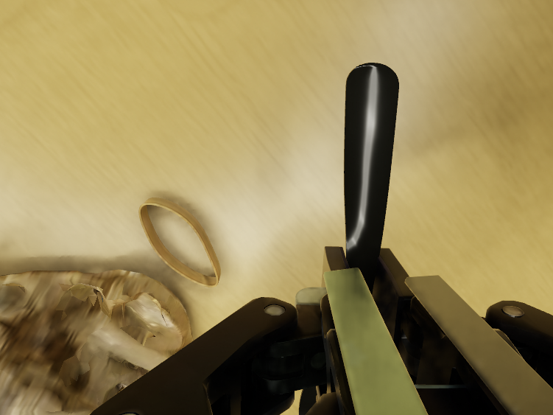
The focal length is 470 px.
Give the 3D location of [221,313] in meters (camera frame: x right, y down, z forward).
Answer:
(-0.031, 0.060, 0.265)

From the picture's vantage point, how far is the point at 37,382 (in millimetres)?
219

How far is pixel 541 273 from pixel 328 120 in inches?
5.86

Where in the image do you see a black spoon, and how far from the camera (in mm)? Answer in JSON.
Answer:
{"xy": [380, 85], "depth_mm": 149}

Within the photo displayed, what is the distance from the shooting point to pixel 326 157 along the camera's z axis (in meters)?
0.24

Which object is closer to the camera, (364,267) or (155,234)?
(364,267)

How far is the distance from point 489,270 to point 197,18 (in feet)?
0.67

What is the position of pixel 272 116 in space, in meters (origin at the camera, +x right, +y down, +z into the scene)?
(-0.002, -0.046, 0.235)

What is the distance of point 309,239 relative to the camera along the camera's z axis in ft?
0.83

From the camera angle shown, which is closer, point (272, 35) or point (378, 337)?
point (378, 337)

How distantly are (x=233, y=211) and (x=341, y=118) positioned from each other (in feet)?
0.24

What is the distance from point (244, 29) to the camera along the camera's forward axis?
0.22m

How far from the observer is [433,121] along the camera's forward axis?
23.8cm

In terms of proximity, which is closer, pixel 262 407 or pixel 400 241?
pixel 262 407

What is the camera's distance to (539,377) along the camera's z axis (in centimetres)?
8.5

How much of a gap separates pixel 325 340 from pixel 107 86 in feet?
0.59

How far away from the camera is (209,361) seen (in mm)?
98

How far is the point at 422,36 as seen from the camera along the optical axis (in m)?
0.23
